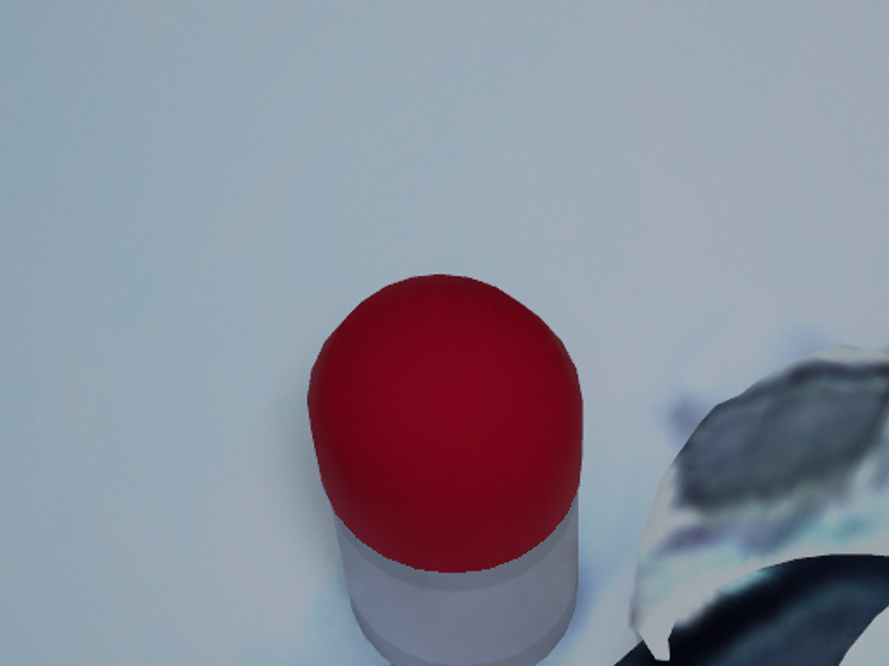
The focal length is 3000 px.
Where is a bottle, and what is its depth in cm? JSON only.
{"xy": [444, 561], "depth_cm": 39.4}
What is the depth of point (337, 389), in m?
0.378
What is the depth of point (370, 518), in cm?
38.8
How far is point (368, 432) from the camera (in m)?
0.375
